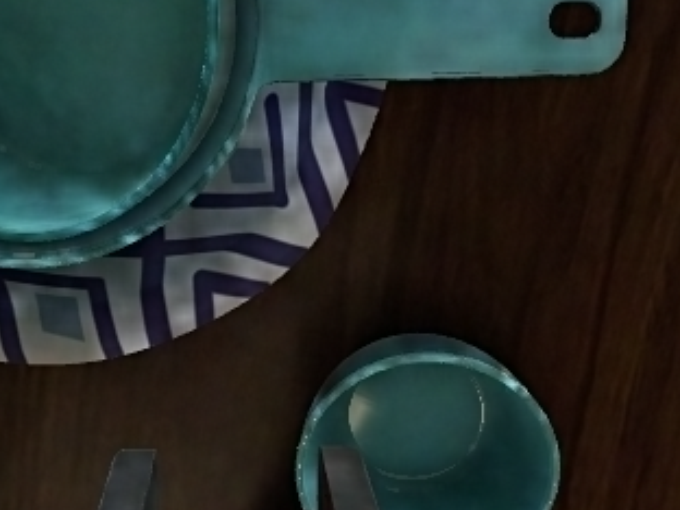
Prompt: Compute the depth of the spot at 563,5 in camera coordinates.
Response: 232 millimeters

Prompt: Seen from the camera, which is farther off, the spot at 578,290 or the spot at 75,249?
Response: the spot at 578,290

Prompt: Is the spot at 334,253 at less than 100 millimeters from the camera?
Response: no

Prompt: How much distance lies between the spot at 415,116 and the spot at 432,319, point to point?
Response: 53 millimeters

